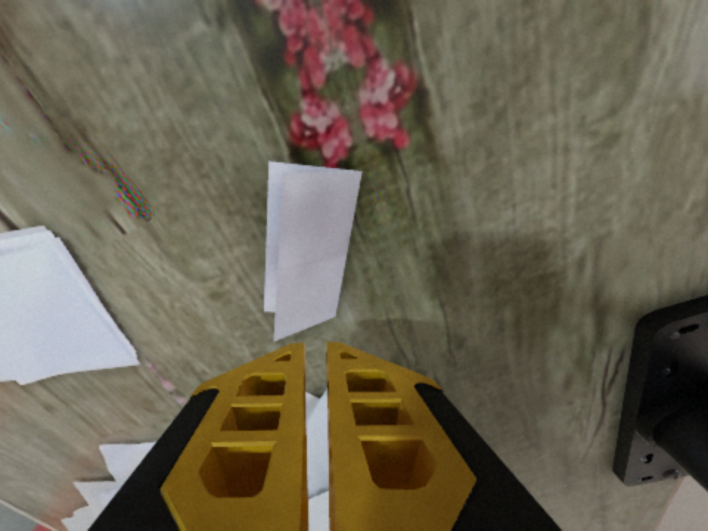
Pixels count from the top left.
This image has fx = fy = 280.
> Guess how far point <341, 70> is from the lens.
10.8 cm
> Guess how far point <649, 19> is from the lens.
12.2 cm
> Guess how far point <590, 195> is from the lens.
15.3 cm
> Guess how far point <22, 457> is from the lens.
18.2 cm
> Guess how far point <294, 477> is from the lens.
4.0 cm
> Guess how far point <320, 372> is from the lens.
18.4 cm
